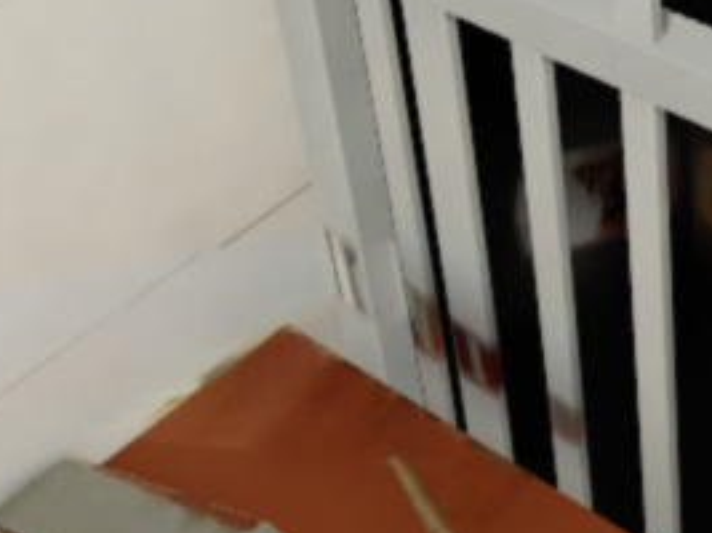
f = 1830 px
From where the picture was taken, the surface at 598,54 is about 115 cm away.
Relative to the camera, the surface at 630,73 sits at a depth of 113 cm.
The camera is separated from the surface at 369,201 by 150 cm.
